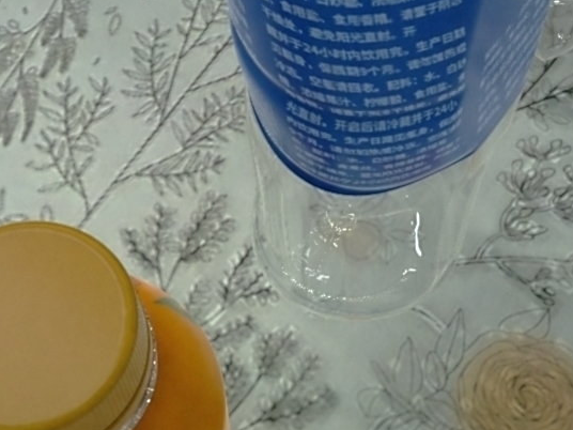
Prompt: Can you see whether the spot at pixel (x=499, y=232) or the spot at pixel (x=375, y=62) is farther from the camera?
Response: the spot at pixel (x=499, y=232)

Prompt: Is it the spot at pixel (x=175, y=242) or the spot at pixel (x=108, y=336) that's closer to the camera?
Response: the spot at pixel (x=108, y=336)

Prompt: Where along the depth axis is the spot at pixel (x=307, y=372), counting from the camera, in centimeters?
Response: 29.0 centimetres

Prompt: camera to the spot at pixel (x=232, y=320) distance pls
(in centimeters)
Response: 29.7 centimetres

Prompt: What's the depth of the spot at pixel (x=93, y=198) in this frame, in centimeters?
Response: 31.5 centimetres

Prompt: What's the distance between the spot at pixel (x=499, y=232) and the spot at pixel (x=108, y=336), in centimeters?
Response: 17.0 centimetres

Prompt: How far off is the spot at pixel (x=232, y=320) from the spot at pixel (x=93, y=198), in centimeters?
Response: 6.0 centimetres

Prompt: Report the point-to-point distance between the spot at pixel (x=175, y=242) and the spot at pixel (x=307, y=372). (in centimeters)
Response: 5.6 centimetres

